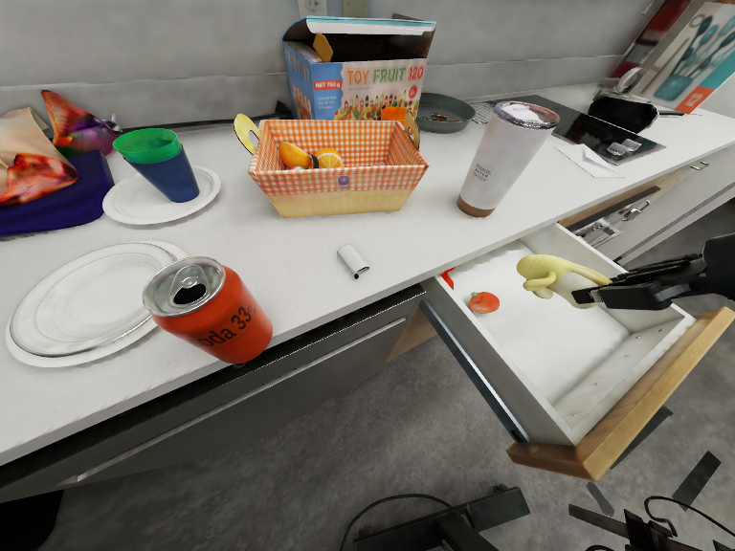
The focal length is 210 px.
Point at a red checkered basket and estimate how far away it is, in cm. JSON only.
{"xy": [359, 182], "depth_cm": 33.6}
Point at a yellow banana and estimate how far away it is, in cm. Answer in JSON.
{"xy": [546, 273], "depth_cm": 35.5}
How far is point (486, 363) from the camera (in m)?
0.374
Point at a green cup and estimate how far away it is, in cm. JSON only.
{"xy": [144, 147], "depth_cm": 35.5}
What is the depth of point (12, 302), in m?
0.269
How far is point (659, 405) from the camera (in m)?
0.285
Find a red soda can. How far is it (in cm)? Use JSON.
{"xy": [209, 300], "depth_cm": 15.8}
